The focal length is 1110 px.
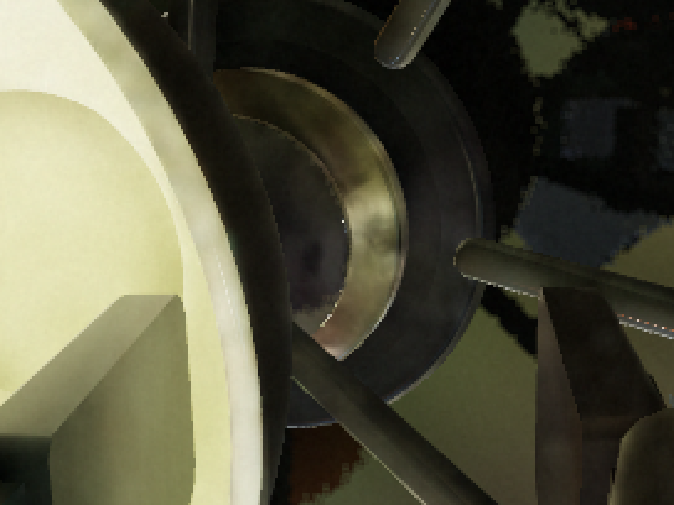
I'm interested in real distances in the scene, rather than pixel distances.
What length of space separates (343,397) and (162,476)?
0.067 meters

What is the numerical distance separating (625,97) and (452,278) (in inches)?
1.82

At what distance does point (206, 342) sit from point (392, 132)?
0.070 meters

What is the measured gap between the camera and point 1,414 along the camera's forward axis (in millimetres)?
78

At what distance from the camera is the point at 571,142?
20.3cm

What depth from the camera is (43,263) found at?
0.172m

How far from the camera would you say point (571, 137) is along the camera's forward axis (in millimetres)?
203

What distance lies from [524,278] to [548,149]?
2.21 inches

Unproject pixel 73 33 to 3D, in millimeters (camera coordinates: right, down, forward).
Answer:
(-33, -28, 146)

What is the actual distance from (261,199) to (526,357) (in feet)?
0.365

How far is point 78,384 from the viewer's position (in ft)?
0.275

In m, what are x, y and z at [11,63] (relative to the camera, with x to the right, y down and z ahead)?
(-0.043, -0.025, 0.156)

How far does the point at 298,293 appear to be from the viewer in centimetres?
19.5

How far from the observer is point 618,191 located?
203mm

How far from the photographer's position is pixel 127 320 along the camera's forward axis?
0.099m

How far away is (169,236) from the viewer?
6.52 inches

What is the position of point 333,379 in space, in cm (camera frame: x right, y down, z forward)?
(0.0, 1.9, 16.8)
